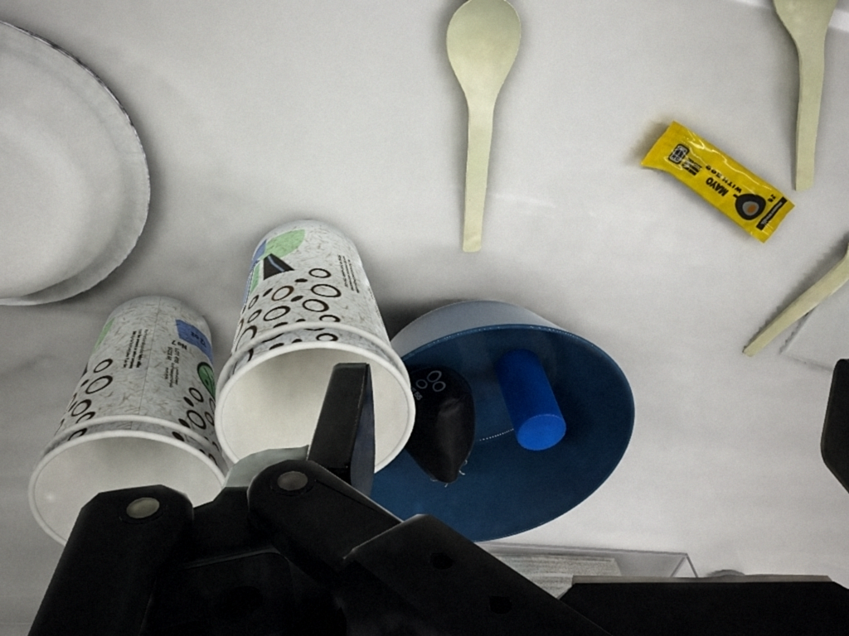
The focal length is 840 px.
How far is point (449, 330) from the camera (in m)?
0.443
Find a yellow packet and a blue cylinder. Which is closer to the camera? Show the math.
Yellow packet: pixel (681, 148), depth ≈ 45.9 cm
Blue cylinder: pixel (526, 374), depth ≈ 50.9 cm
Depths: 45.9 < 50.9
Closer to the camera: yellow packet
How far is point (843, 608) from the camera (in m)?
0.094
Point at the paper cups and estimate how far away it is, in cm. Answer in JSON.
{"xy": [130, 361], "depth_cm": 41.6}
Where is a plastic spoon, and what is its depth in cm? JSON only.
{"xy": [485, 42], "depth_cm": 41.3}
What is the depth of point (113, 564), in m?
0.097
